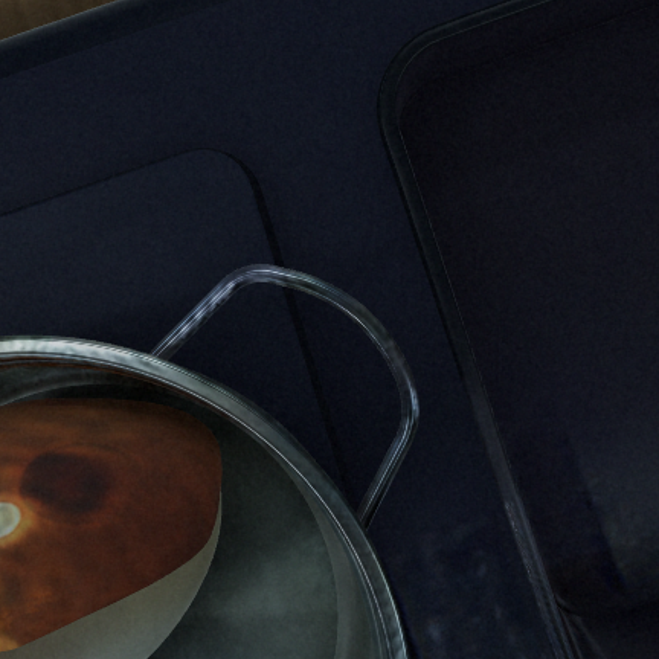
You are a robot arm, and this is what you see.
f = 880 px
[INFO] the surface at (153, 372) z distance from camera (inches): 4.6
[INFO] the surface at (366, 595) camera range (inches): 4.9
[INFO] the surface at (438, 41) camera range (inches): 6.0
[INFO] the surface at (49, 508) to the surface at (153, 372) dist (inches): 0.8
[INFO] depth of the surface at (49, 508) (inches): 4.3
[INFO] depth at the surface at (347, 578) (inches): 5.9
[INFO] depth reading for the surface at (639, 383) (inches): 7.4
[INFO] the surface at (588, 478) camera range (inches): 7.5
